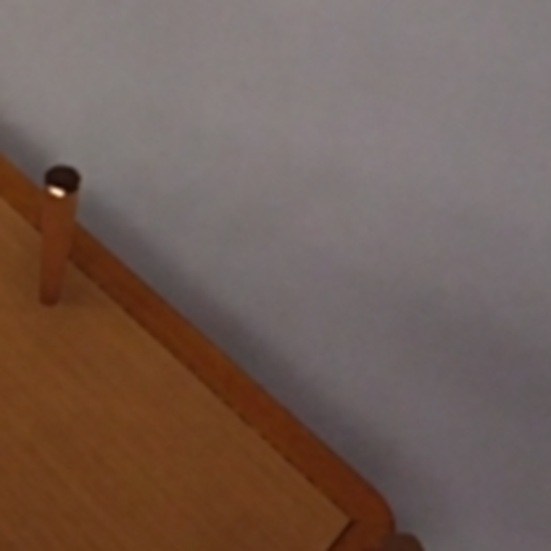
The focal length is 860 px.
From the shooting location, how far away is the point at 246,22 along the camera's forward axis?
8.04 inches

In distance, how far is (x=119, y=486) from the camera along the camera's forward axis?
0.561 ft

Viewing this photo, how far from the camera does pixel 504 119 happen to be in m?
0.19

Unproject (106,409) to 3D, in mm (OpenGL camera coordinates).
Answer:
(-35, -28, -178)

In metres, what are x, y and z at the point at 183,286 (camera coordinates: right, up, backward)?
(-0.023, -0.002, -0.210)

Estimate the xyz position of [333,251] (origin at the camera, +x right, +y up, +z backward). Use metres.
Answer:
(0.013, 0.006, -0.201)

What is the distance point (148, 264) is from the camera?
0.696 feet

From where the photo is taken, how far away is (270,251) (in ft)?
0.67

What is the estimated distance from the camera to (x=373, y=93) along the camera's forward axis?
19.8 centimetres

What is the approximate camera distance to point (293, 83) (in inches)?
7.95

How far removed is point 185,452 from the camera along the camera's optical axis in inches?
7.03

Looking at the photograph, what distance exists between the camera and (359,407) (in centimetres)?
20.1
